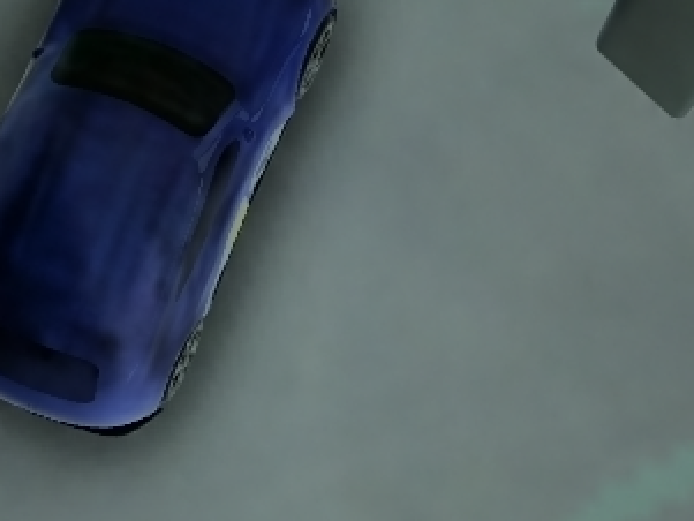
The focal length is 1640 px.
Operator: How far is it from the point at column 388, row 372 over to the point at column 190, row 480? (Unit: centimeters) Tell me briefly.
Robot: Approximately 2.9 cm.
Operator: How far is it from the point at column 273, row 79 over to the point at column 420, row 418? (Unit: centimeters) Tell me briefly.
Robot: Approximately 4.8 cm.
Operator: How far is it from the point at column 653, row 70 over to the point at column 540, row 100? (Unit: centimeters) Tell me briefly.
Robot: Approximately 12.3 cm.
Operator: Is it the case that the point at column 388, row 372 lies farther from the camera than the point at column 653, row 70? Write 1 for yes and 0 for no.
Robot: 1
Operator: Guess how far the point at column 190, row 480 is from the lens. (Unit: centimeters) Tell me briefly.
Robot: About 21.2 cm from the camera.
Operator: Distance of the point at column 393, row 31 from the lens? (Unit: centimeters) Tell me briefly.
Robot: It's about 21.8 cm away.
